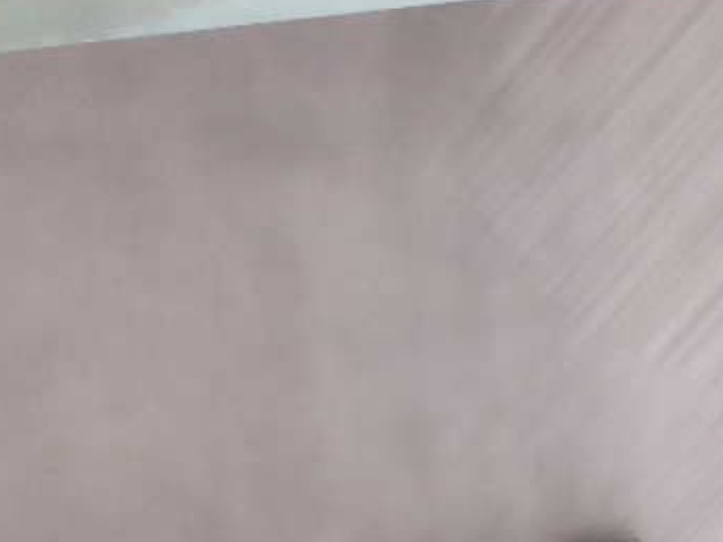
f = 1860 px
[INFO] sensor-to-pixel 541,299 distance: 0.531m
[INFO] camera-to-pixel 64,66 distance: 0.459m
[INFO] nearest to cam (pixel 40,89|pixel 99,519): pixel 40,89
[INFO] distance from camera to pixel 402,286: 0.517m
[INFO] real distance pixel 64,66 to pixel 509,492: 0.197m
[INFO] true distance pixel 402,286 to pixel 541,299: 0.043m
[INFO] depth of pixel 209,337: 0.510m
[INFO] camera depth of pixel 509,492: 0.566m
